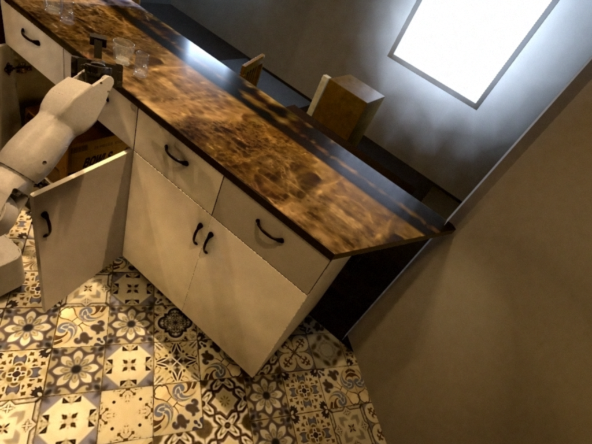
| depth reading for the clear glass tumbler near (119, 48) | 1.43 m |
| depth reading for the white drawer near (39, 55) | 1.59 m |
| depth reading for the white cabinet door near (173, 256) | 1.65 m |
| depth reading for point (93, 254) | 1.66 m |
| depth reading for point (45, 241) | 1.33 m |
